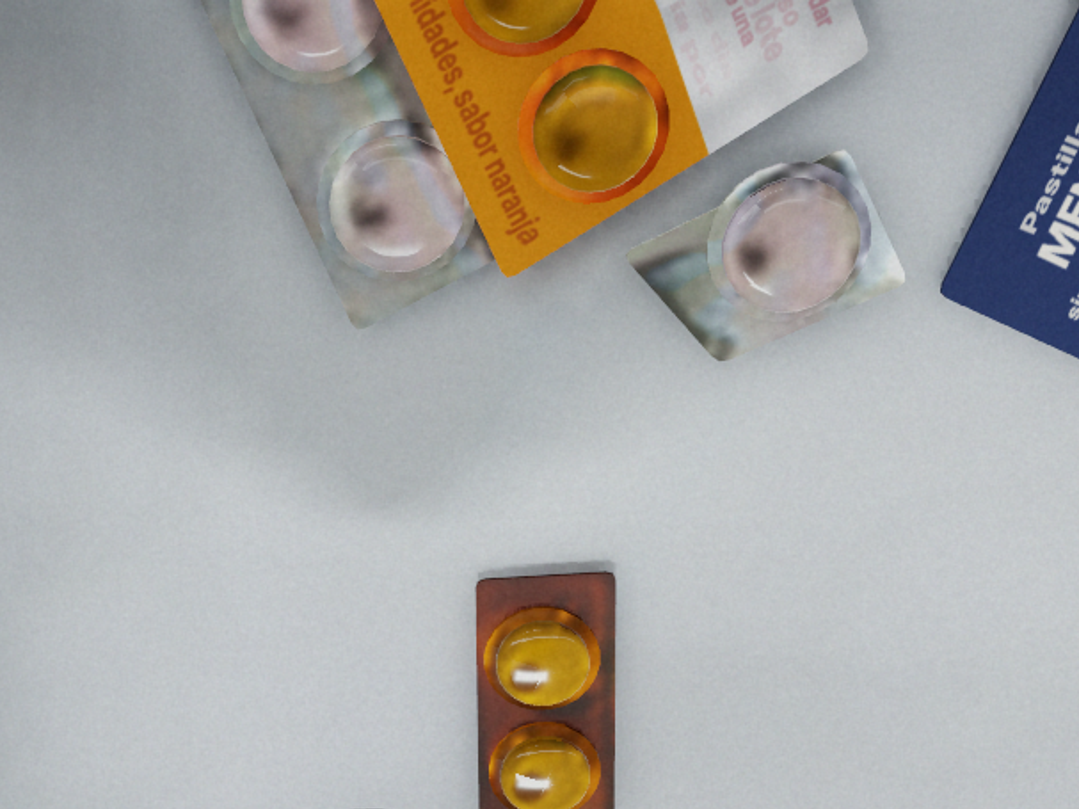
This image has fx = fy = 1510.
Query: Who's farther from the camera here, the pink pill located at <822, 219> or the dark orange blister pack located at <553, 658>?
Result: The dark orange blister pack is further.
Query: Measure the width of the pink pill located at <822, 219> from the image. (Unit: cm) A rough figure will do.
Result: About 2 centimeters across.
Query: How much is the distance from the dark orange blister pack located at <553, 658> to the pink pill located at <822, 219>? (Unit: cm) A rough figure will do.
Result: The distance is about 5 centimeters.
